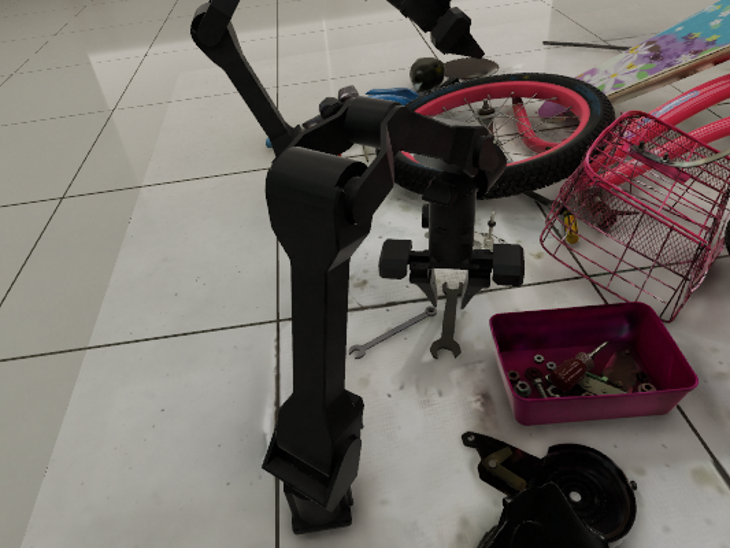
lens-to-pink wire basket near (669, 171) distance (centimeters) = 77.6
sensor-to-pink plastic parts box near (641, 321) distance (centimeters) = 71.8
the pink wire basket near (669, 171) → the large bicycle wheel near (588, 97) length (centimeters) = 38.5
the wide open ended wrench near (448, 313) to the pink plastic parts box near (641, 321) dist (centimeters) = 25.5
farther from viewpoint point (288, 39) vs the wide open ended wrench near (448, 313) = point (288, 39)
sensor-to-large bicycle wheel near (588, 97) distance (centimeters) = 109.8
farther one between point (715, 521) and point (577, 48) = point (577, 48)
